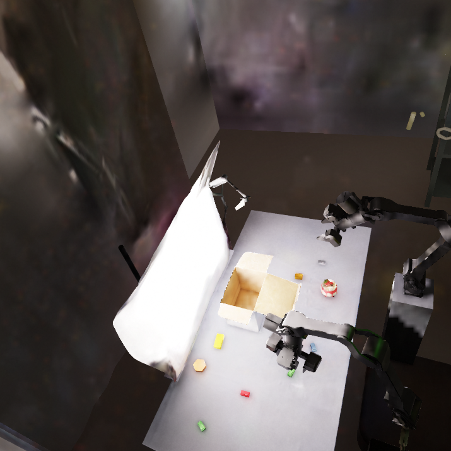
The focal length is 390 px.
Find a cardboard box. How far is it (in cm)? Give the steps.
Pixel: (246, 303)
Opposite edges: (250, 329), (272, 255)
Apparent size = √((272 − 250)² + (329 − 255)²) = 77 px
Actual size ≈ 32.0 cm
Depth = focal length × actual size / apparent size = 390 × 32.0 / 77 = 162.1 cm
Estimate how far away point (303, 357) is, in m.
1.331
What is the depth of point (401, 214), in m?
1.283
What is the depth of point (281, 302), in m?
1.486
